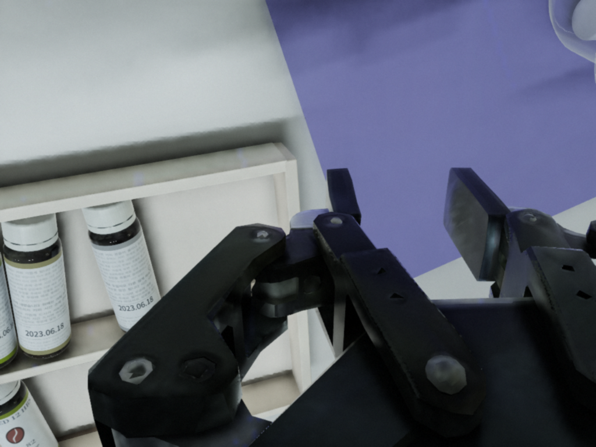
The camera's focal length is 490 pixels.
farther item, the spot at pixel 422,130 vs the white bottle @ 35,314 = spot at pixel 422,130
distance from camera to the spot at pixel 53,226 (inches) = 8.5
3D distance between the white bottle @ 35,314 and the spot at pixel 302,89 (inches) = 6.4
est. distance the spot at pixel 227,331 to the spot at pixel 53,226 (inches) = 5.9
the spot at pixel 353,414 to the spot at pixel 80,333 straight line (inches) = 8.9
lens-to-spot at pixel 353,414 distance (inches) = 3.0
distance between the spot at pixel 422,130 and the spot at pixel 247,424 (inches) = 8.5
